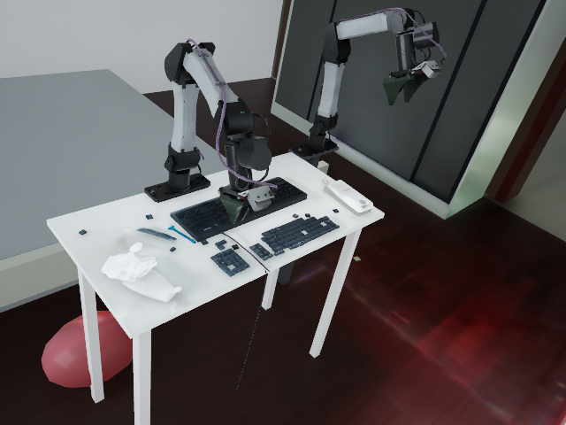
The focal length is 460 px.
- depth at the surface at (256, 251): 1.22 m
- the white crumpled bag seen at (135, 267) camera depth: 1.05 m
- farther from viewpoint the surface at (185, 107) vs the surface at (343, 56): the surface at (343, 56)
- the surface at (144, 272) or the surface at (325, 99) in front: the surface at (144, 272)
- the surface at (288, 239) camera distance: 1.29 m
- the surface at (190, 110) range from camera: 1.23 m
